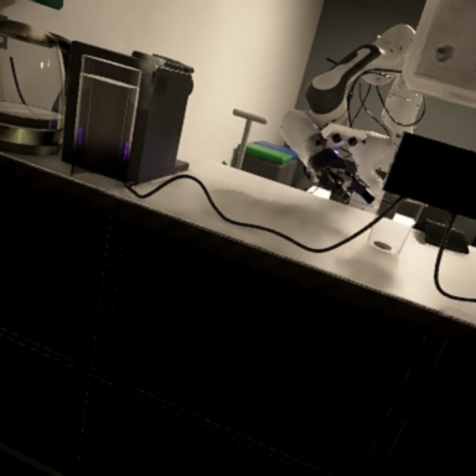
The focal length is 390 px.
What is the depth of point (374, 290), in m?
0.64
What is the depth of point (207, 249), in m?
0.69
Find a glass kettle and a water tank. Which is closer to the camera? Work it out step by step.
Glass kettle: pixel (8, 145), depth: about 77.5 cm
Water tank: pixel (109, 130), depth: about 69.4 cm
Comparison: 69.4 < 77.5
Closer to the camera: water tank
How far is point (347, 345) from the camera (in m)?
0.68
